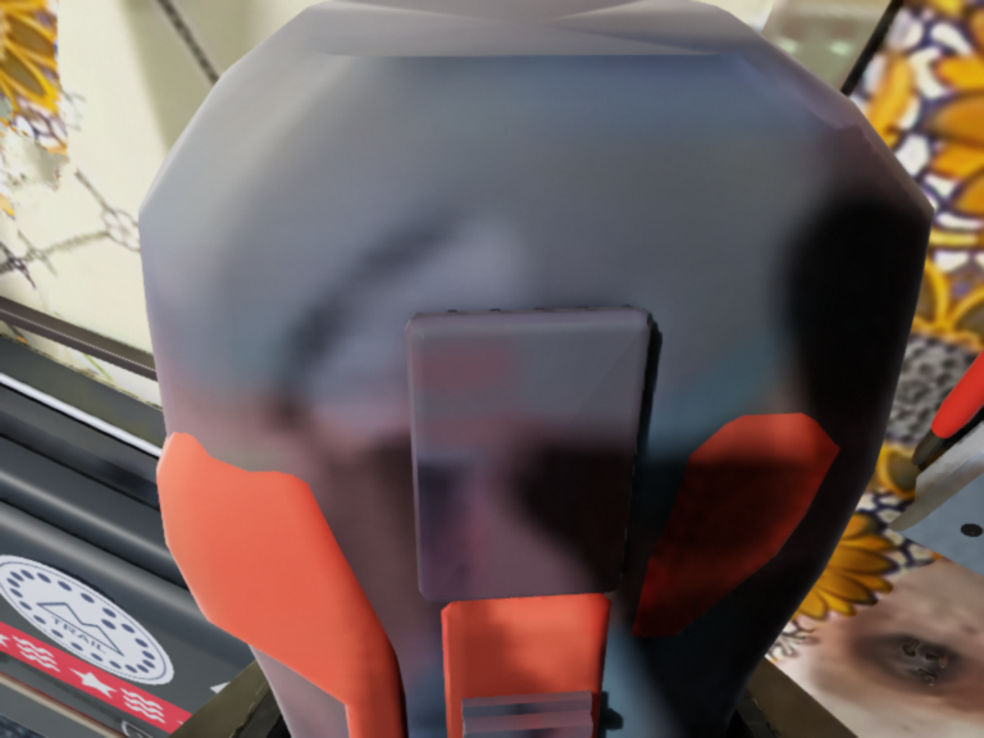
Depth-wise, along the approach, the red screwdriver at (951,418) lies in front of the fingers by 0.10 meters.
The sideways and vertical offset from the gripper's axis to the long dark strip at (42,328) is 0.15 meters left and 0.05 meters down.
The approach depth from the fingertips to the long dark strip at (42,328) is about 0.21 meters.
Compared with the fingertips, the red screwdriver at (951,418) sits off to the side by 0.09 meters right.
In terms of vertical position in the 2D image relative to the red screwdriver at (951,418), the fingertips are further down.
